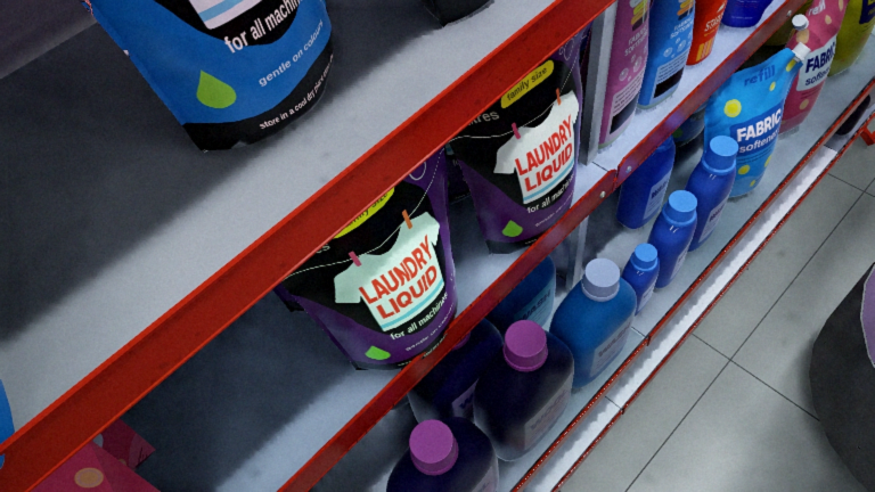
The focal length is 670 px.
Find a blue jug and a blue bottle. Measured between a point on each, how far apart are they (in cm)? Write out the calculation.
Blue jug: pixel (594, 325), depth ~ 89.5 cm
Blue bottle: pixel (683, 205), depth ~ 97.8 cm
Gap across the image ~ 22.2 cm
Depth gap = 97.8 - 89.5 = 8.3 cm
Distance = sqrt(gap across the image**2 + depth gap**2) = sqrt(22.2**2 + 8.3**2) = 23.7 cm
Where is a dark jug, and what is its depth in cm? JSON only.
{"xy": [510, 421], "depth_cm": 84.8}
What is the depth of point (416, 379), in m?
0.736
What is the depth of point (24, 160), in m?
0.500
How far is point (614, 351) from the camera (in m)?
1.004
